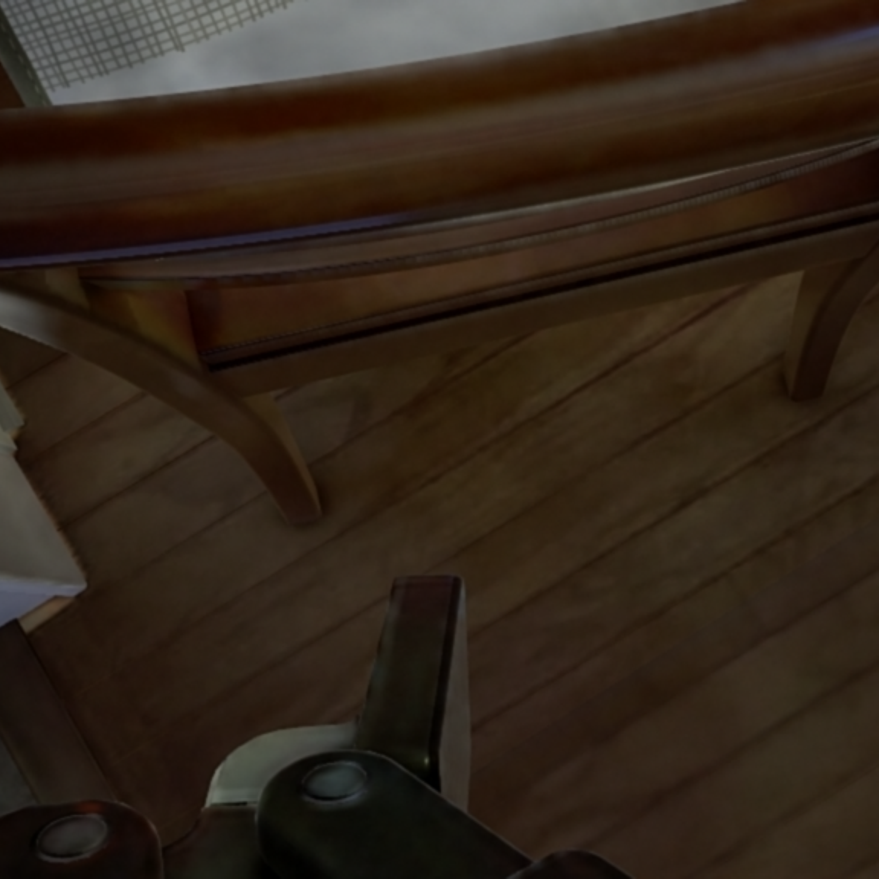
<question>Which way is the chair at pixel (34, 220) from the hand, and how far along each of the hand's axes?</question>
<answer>I can touch the chair with my fingertips by moving 99 millimetres left, 34 millimetres up and 35 millimetres forward.</answer>
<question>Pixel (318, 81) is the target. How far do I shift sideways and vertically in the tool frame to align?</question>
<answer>The in-plane displacement from the gripper axis to pixel (318, 81) amounts to 66 millimetres left and 48 millimetres up.</answer>
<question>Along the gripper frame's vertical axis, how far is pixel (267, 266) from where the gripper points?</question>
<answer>The gripper's vertical error to pixel (267, 266), expressed in its own frame, is 50 millimetres down.</answer>
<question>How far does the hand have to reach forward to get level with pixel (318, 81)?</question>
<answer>Measured along the approach axis, the fingertips are short of pixel (318, 81) by 56 millimetres.</answer>
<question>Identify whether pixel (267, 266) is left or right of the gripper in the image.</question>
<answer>Pixel (267, 266) is positioned to the gripper's left.</answer>
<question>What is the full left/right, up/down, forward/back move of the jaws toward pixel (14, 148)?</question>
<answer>In gripper coordinates, the offset from the fingertips to pixel (14, 148) is 103 millimetres left, 41 millimetres up and 43 millimetres forward.</answer>
